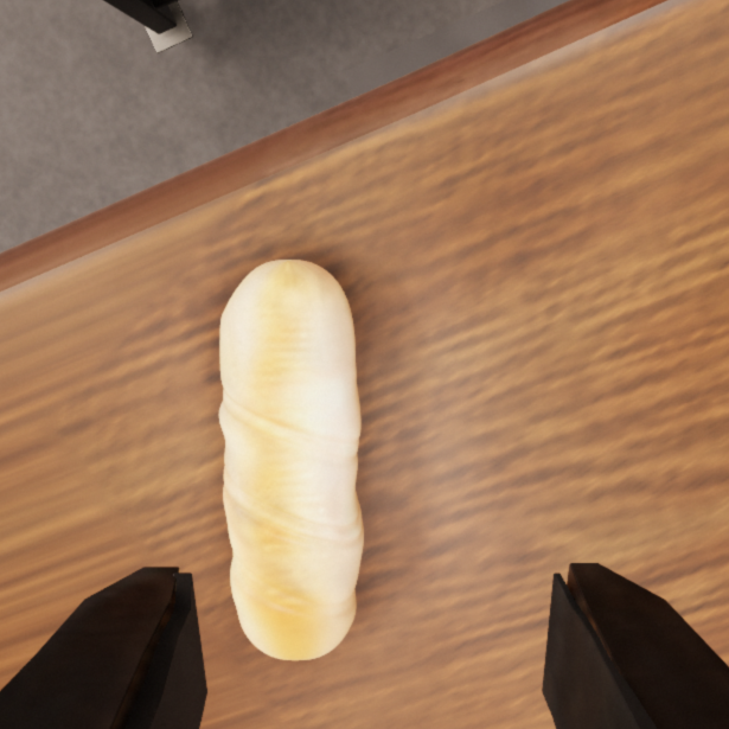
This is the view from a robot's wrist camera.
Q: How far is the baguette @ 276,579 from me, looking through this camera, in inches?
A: ~5.4 inches
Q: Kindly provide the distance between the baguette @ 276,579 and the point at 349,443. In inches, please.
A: ~1.4 inches
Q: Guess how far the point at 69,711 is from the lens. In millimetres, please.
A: ~62 millimetres
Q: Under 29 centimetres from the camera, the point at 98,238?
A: yes
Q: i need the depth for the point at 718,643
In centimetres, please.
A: ~17.9 centimetres
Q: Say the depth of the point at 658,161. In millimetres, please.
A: ~132 millimetres
